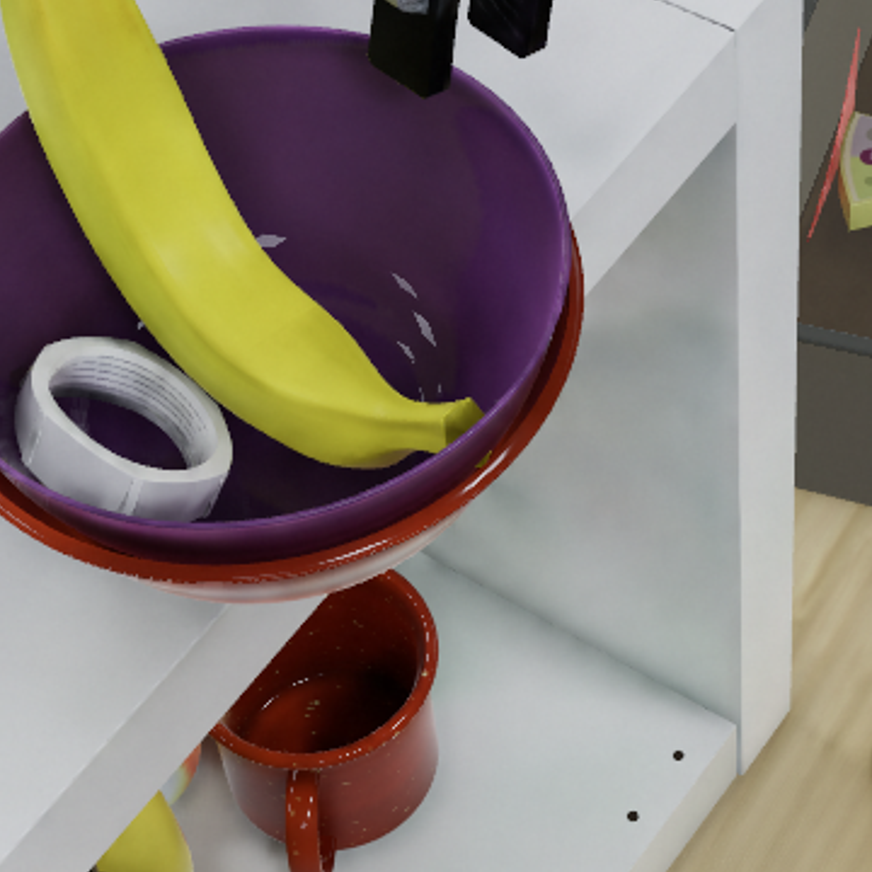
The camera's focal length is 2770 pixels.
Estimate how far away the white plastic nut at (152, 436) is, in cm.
67.7
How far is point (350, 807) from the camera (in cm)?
102.5
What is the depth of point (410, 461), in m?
0.69
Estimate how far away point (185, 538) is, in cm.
61.4
